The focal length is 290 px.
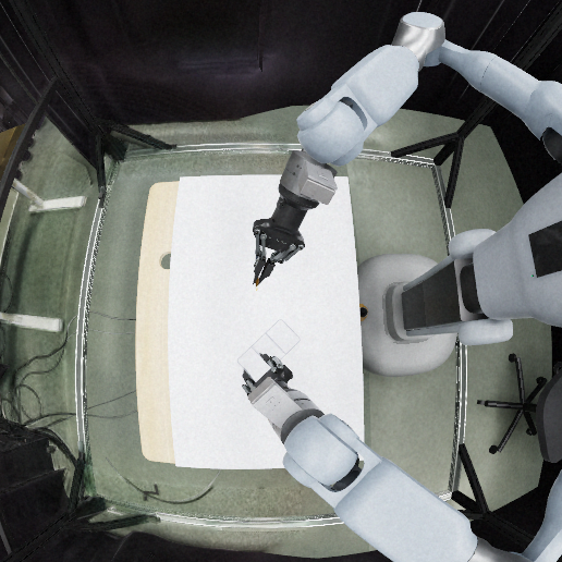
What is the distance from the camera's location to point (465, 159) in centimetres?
170.2

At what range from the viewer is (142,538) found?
1037 mm

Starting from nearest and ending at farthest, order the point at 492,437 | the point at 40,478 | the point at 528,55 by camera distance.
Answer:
the point at 528,55 → the point at 40,478 → the point at 492,437

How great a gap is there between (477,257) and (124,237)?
1.585 m

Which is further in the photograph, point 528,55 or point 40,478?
point 40,478

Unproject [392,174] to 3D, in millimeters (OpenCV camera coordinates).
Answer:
(672, -646, 1619)

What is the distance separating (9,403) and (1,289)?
2.431 ft

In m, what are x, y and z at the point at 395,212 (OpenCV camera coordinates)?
(0.653, -0.390, 1.562)

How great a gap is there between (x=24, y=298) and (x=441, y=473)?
8.809 feet

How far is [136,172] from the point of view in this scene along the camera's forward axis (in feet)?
5.051

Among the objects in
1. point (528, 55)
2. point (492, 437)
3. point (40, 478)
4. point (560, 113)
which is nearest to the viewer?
point (560, 113)

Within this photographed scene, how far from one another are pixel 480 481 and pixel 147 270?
6.931 feet

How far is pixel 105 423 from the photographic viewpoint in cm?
123.7

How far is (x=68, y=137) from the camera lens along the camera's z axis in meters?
1.141

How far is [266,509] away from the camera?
3.901 ft

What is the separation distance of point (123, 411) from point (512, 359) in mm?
2237

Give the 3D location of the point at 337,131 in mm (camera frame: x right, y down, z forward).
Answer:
(72, -197, 347)

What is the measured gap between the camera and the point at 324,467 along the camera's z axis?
29.2cm

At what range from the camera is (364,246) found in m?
1.506

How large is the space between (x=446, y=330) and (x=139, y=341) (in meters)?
0.832

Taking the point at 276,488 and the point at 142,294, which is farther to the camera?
the point at 276,488

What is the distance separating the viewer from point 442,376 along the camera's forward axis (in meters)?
1.376

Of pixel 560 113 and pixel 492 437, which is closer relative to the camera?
pixel 560 113
